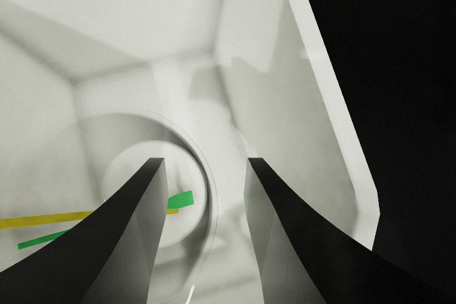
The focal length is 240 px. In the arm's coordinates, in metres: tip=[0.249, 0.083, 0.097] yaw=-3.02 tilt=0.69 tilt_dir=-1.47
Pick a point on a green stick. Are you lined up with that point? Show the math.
Green stick: pixel (177, 198)
Where the gripper would land if it went straight down: (205, 178)
Gap right in the image ≈ -0.020 m
Gap up in the image ≈ -0.014 m
Image right, in the arm's axes = (cos(yaw), sin(yaw)) = (cos(-3.02), sin(-3.02)) = (-0.993, -0.121)
Image up, in the arm's axes = (-sin(yaw), cos(yaw)) = (0.121, -0.993)
Move = gap right × image right + gap up × image up = -0.020 × (-0.993, -0.121) + (-0.014) × (0.121, -0.993) = (0.018, 0.016) m
Goal = tip + move = (0.249, 0.083) + (0.018, 0.016) = (0.267, 0.099) m
Length of the move = √(0.018² + 0.016²) = 0.024 m
Lined up (within 0.02 m)? 0.024 ≥ 0.02, so no
